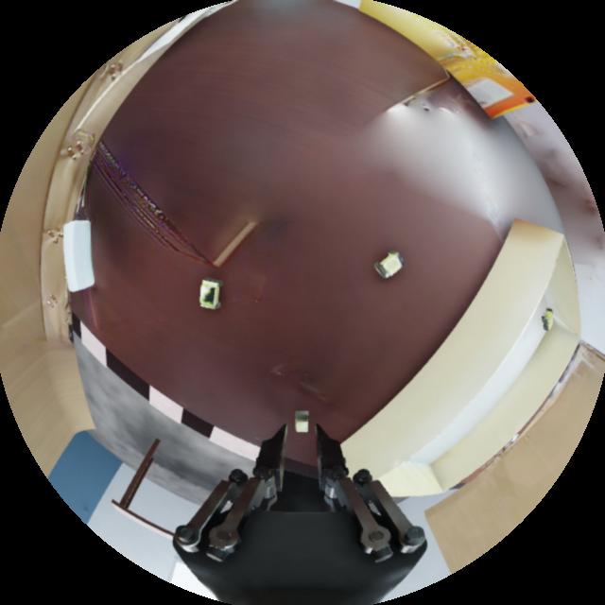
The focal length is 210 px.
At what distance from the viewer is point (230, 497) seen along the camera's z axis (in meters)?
0.062

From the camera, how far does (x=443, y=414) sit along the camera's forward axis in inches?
3.99

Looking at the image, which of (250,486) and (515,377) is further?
(515,377)

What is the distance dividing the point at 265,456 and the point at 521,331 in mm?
166

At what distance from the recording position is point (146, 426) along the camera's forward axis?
3.900 feet

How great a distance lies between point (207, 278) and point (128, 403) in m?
1.797

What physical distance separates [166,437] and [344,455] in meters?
1.782

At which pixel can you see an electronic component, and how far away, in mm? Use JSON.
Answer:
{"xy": [388, 265], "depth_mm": 112}

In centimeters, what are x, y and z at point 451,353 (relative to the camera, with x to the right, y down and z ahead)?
(10.4, 3.5, 12.1)

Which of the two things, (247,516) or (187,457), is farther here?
(187,457)

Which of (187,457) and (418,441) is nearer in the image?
(418,441)

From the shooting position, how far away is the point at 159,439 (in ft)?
4.021

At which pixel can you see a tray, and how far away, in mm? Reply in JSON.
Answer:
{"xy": [458, 386], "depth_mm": 103}

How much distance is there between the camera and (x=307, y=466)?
0.613ft

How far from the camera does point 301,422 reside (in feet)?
0.478

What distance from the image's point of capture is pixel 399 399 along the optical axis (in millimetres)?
142

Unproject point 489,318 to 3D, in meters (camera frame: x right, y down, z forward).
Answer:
(0.124, 0.010, 0.103)

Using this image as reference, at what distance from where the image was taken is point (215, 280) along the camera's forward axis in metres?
0.122

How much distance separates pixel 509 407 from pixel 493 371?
0.531ft
